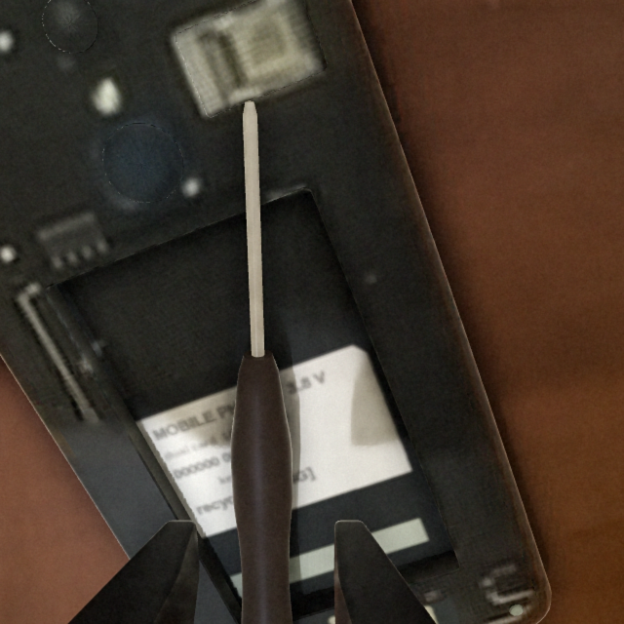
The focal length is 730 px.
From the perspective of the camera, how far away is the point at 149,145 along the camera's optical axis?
0.101m

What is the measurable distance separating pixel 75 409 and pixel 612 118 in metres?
0.095

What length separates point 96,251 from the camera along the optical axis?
4.24 inches

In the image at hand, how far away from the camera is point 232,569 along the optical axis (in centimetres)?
13.7

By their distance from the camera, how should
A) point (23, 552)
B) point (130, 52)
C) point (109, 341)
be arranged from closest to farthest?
1. point (130, 52)
2. point (109, 341)
3. point (23, 552)

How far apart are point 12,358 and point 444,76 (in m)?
0.079

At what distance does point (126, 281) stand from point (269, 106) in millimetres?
36

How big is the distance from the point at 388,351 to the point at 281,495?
1.13 inches

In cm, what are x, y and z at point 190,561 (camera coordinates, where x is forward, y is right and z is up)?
(10.2, -1.7, -3.5)

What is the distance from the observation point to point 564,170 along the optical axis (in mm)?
112

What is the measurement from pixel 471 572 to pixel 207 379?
0.060 metres

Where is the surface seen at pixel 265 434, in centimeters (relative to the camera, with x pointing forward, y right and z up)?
(11.2, -0.7, -1.9)

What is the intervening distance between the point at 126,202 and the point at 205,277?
0.017 m

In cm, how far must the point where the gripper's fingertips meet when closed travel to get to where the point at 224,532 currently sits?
2.6

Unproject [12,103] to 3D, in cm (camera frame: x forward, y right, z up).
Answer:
(9.9, -4.1, 2.8)

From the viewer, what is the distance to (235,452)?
0.114 meters

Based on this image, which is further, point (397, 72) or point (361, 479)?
point (361, 479)

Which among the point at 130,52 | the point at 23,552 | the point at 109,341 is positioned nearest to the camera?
the point at 130,52

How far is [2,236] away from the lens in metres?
0.107

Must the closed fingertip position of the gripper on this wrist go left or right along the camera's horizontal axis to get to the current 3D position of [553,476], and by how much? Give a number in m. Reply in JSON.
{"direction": "right", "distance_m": 0.051}

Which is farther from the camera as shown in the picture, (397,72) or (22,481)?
(22,481)

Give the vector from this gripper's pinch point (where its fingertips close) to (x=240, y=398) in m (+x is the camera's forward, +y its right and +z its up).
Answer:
(0.002, -0.004, 0.023)

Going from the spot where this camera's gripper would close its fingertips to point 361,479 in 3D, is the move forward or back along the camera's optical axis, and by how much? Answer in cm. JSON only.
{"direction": "forward", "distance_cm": 1.9}

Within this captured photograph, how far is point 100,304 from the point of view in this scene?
0.379 feet

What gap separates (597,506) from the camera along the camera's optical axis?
13.6cm

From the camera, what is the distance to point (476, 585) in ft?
0.436

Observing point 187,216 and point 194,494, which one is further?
point 194,494
